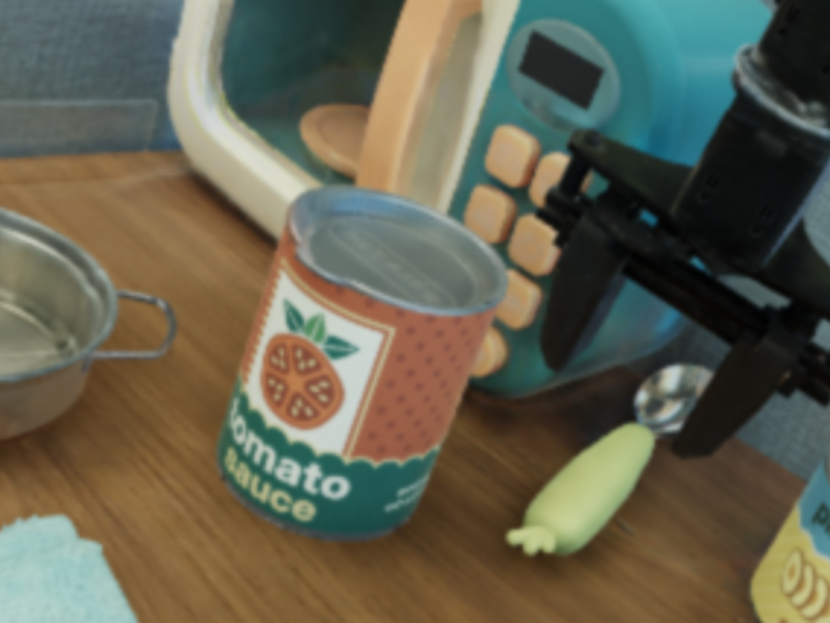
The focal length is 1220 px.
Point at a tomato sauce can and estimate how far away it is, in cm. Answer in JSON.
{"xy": [314, 367], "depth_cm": 32.7}
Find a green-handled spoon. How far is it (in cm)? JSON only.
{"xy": [577, 492], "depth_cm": 39.0}
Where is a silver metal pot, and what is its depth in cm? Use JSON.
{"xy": [4, 326], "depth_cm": 38.7}
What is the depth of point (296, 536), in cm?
35.3
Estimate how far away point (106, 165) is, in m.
0.507
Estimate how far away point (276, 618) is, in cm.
32.3
